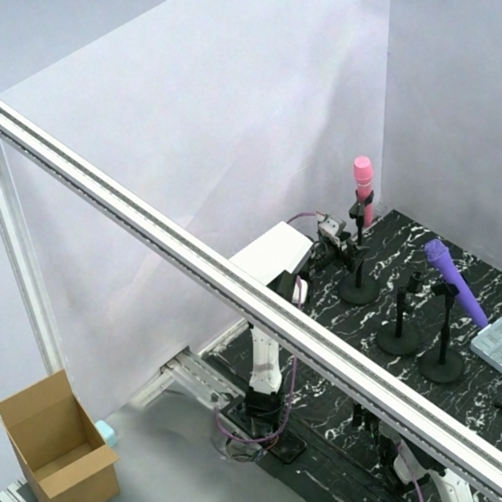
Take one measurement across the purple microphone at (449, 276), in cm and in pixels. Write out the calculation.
True size ≈ 23.0 cm
Endpoints: (430, 240), (477, 326)
Apparent size = √((477 - 430)² + (326 - 240)²) = 98 px
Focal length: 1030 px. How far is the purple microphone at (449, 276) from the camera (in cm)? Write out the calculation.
Depth = focal length · true size / apparent size = 1030 · 23.0 / 98 = 241.7 cm
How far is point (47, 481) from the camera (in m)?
2.130
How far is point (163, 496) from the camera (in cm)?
232.8
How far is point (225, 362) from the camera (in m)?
2.579
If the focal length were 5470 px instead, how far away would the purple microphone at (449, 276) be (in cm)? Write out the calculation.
Depth = focal length · true size / apparent size = 5470 · 23.0 / 98 = 1283.8 cm
